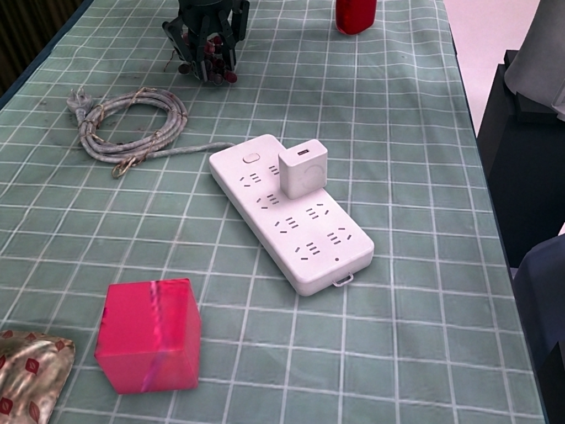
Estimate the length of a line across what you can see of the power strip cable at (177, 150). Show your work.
True span ≈ 11.4 cm
Endpoints: (146, 155), (231, 143)
Span in pixels = √((231 − 146)² + (155 − 143)²) = 86 px
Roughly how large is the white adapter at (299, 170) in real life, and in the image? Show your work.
True span ≈ 5.6 cm
Endpoints: (279, 178), (327, 160)
Span in pixels = √((327 − 279)² + (178 − 160)²) = 51 px
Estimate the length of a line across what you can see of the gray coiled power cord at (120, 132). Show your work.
True span ≈ 14.1 cm
Endpoints: (77, 133), (181, 132)
Span in pixels = √((181 − 77)² + (133 − 132)²) = 104 px
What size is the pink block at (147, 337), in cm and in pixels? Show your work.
True span ≈ 9.7 cm
Endpoints: (143, 281), (151, 391)
Span in pixels = √((151 − 143)² + (391 − 281)²) = 110 px
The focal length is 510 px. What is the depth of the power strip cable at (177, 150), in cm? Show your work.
Depth = focal length × true span ÷ span in pixels = 510 × 11.4 ÷ 86 = 67.6 cm
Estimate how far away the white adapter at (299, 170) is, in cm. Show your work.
Depth = focal length × true span ÷ span in pixels = 510 × 5.6 ÷ 51 = 56.0 cm
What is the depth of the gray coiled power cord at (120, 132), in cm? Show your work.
Depth = focal length × true span ÷ span in pixels = 510 × 14.1 ÷ 104 = 69.1 cm
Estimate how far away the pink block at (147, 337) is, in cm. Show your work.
Depth = focal length × true span ÷ span in pixels = 510 × 9.7 ÷ 110 = 45.0 cm
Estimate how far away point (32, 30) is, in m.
1.14
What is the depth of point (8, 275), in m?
0.55
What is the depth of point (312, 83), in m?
0.79
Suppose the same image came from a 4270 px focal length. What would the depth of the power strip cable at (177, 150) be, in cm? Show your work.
Depth = focal length × true span ÷ span in pixels = 4270 × 11.4 ÷ 86 = 566.0 cm
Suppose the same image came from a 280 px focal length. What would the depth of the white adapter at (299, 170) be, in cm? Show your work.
Depth = focal length × true span ÷ span in pixels = 280 × 5.6 ÷ 51 = 30.7 cm
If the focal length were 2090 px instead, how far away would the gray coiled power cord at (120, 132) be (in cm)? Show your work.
Depth = focal length × true span ÷ span in pixels = 2090 × 14.1 ÷ 104 = 283.4 cm
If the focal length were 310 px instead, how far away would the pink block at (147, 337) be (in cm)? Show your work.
Depth = focal length × true span ÷ span in pixels = 310 × 9.7 ÷ 110 = 27.3 cm
